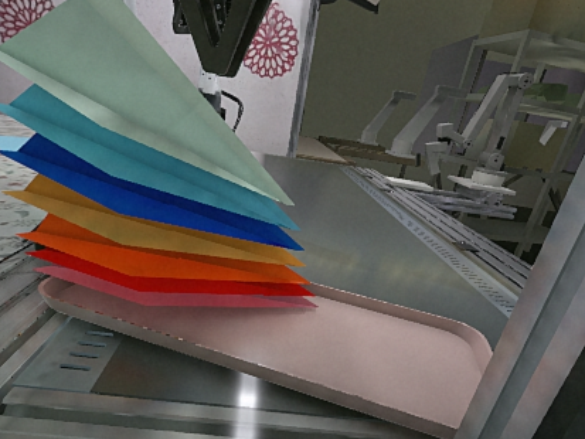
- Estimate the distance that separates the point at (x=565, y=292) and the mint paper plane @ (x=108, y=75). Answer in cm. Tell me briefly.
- It's about 27.3 cm.
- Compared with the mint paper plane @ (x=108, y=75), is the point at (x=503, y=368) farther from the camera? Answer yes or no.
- no
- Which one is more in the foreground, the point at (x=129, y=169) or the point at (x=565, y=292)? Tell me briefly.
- That would be the point at (x=565, y=292).
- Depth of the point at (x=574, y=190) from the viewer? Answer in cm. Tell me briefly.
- 11.7 cm, roughly.
